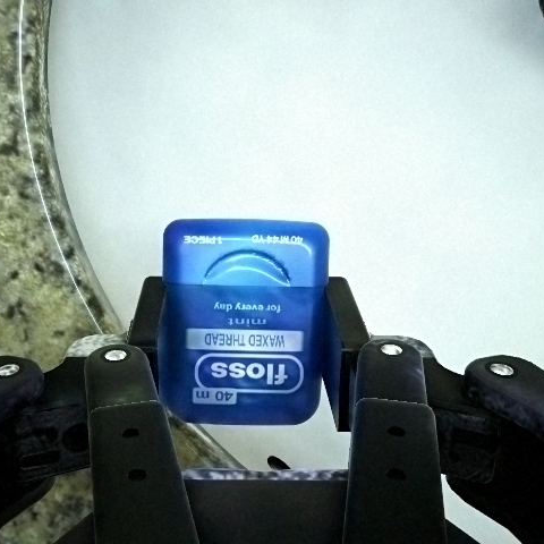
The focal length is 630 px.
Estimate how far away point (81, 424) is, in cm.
11.6
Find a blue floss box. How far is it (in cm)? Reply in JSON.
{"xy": [262, 320], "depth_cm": 15.0}
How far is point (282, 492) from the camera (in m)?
0.09
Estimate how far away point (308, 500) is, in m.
0.09
